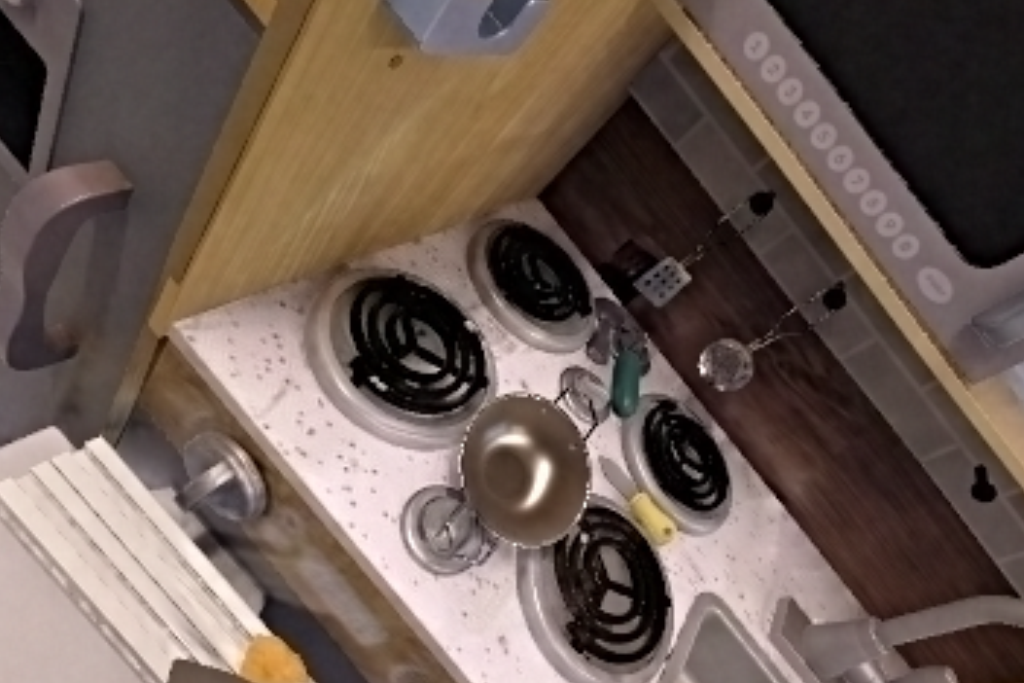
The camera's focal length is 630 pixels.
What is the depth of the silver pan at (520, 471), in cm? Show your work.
Physical size ≈ 8.6 cm
Opposite edges: (461, 464), (588, 490)
Size in pixels = √((588 − 461)² + (490 − 464)²) = 130 px
Distance = focal length × physical size / size in pixels = 630 × 8.6 / 130 = 41.7 cm
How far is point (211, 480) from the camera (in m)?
0.340
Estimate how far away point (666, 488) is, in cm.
51.7
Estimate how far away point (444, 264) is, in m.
0.495
